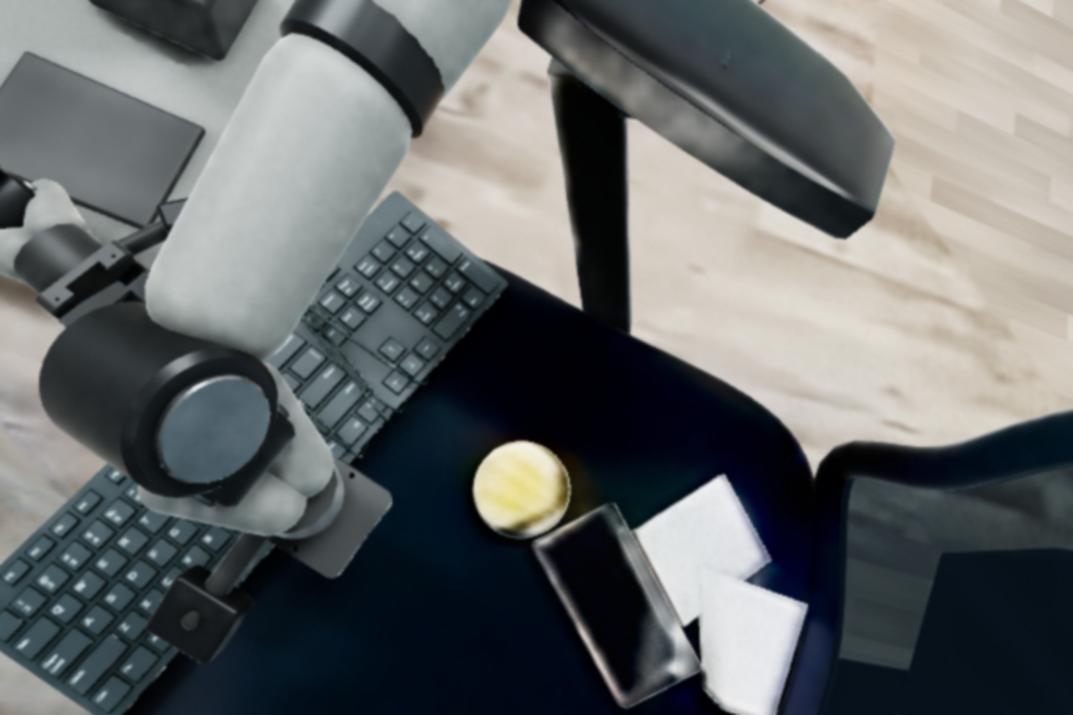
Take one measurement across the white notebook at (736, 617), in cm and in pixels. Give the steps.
Real span ≈ 18.3 cm
Opposite edges: (667, 508), (782, 689)
Span in pixels = sqrt((782 - 667)^2 + (689 - 508)^2) = 214 px
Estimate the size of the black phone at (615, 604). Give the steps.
Real span ≈ 16.0 cm
Opposite edges: (571, 522), (661, 690)
Span in pixels = sqrt((661 - 571)^2 + (690 - 522)^2) = 191 px
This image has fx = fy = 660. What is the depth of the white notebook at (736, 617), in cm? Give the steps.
Distance from the camera = focal length * real span / span in pixels = 660 * 18.3 / 214 = 56.4 cm
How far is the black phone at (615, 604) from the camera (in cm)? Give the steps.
Distance from the camera = focal length * real span / span in pixels = 660 * 16.0 / 191 = 55.3 cm
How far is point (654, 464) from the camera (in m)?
0.609
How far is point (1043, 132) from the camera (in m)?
1.535
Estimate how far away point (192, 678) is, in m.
0.476
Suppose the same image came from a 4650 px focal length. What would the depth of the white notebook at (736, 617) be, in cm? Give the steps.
Distance from the camera = focal length * real span / span in pixels = 4650 * 18.3 / 214 = 397.6 cm
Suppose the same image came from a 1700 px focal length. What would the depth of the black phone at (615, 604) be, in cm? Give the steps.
Distance from the camera = focal length * real span / span in pixels = 1700 * 16.0 / 191 = 142.4 cm
